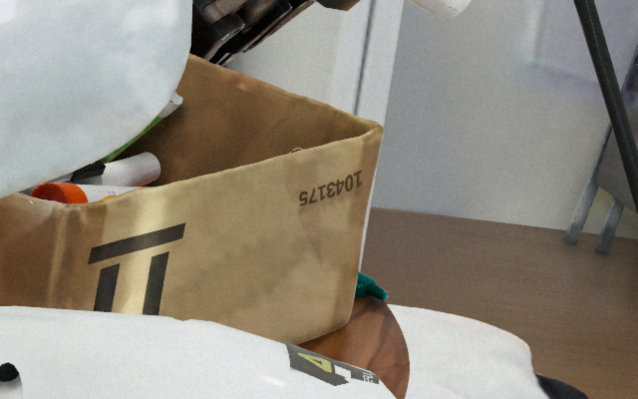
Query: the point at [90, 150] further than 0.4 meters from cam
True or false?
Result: true
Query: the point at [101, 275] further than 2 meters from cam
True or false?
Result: false
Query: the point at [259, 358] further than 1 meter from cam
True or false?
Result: false
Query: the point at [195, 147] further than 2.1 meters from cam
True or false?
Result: false
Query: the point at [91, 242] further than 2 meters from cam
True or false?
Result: false
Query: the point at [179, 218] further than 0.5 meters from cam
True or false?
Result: true
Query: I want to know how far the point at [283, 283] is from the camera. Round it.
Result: 1.16 meters
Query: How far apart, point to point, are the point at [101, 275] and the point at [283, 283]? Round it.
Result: 0.14 meters
